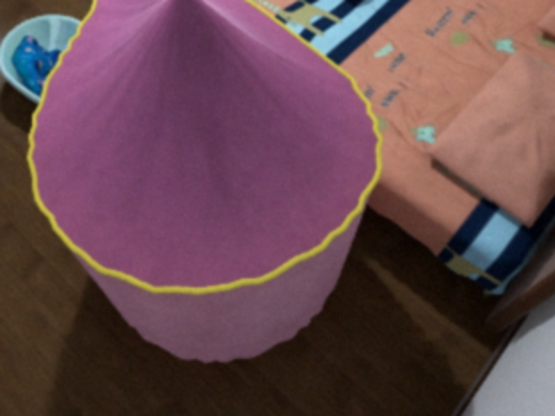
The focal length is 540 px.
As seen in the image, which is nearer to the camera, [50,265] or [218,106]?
[218,106]

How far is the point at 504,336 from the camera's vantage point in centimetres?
222.5

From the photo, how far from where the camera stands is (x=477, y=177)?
192.0 cm

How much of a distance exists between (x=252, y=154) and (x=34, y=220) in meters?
1.442

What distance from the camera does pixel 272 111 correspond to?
140.8 centimetres

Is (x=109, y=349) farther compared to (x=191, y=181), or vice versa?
(x=109, y=349)

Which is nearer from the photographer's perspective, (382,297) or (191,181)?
(191,181)

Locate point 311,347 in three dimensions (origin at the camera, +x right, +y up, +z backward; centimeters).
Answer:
(12.8, -54.2, -217.2)

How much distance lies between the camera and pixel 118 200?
138.8 centimetres

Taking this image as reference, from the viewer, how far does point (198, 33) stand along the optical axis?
1283 millimetres

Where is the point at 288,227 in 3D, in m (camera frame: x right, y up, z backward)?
(0.026, -0.050, -1.416)

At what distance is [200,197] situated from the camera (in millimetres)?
1369

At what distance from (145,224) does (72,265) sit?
1076mm

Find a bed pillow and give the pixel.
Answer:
(539, 131)

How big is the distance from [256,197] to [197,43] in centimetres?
41.6

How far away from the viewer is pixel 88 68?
156.4 centimetres

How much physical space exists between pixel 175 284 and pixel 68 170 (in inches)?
17.69

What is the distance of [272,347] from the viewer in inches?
85.25
